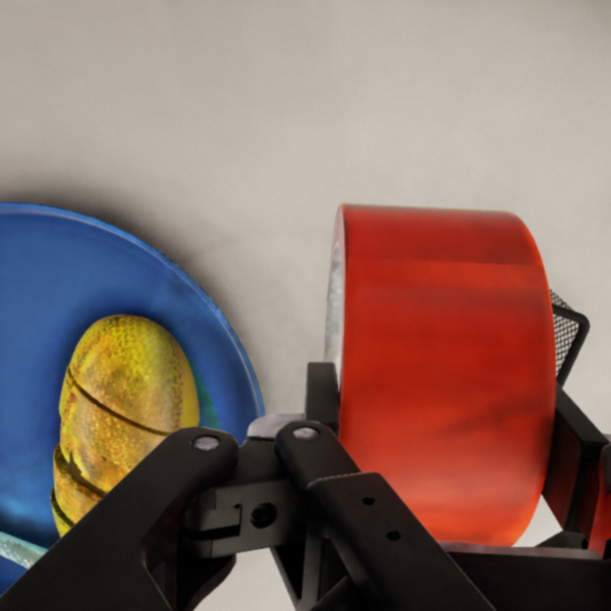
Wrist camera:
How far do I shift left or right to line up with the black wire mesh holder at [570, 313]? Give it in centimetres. Approximately 7.7 cm to the right.
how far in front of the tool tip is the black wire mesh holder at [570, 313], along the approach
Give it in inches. That'd be 3.9 in.
